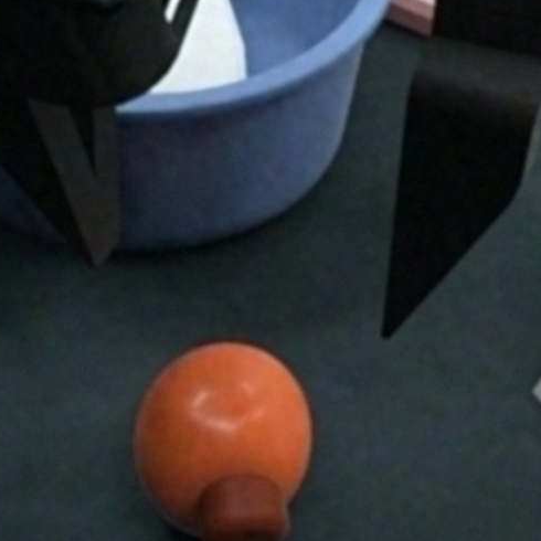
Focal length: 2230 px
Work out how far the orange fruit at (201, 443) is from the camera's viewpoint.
I'd estimate 39.4 cm.
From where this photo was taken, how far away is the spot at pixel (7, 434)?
Looks like 43.8 cm.
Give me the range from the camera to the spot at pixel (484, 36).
Roughly 32.1 cm.
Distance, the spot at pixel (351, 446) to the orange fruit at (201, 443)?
Looks like 5.0 cm.
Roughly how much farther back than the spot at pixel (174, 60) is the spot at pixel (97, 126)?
13.6 cm, approximately.
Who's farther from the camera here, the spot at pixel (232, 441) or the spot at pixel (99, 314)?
Looks like the spot at pixel (99, 314).
